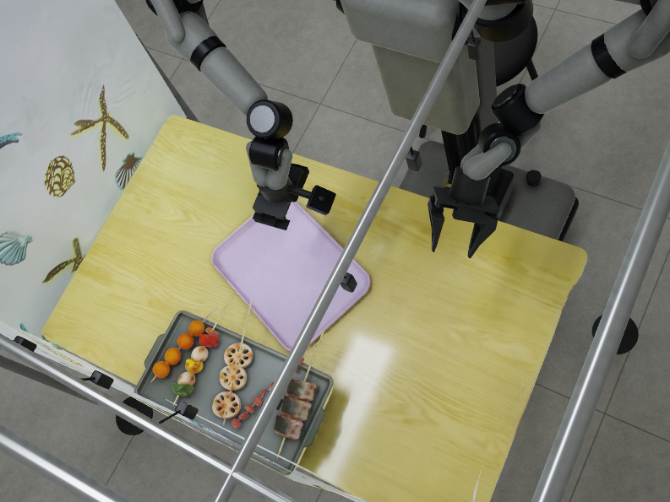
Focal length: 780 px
Range to the orange ball skewer at <195, 326>? Roughly is fine.
1.5 metres.
Please tell me the depth of the dark chunk skewer at <298, 412> as seen from the camera. Roughly is fine.
1.4 metres.
What's the range from the camera to the point at <281, 186>? Roughly is fine.
1.4 metres.
